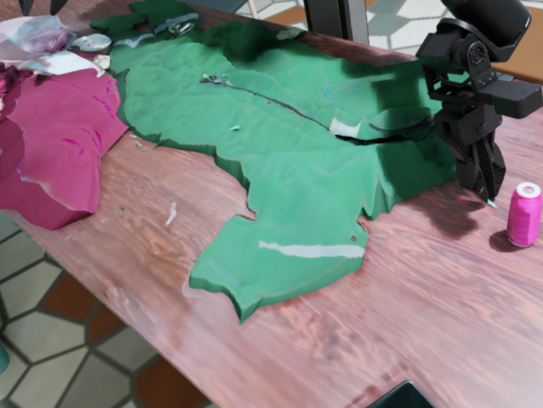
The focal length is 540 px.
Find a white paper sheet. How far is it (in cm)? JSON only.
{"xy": [73, 62], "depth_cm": 161.7}
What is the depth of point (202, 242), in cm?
98.0
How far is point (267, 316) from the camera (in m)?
0.83
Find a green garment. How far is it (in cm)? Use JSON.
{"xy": [307, 134], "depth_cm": 111.3}
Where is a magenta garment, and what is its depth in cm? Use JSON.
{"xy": [50, 131], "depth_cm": 127.8}
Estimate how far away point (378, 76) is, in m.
1.20
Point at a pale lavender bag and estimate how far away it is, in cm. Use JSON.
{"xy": [38, 43], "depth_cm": 165.8}
